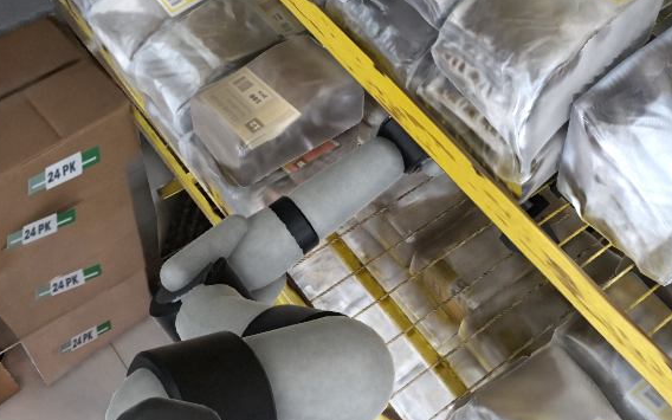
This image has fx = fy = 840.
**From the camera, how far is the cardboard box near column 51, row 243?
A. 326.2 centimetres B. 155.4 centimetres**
B

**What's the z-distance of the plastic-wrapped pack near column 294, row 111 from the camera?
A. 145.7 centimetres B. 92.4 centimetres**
B

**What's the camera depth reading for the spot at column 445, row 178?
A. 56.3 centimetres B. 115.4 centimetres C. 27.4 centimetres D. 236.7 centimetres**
B

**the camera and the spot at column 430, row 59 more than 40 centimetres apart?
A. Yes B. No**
A

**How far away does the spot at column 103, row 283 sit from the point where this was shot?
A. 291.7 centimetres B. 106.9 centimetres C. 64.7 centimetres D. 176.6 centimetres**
D

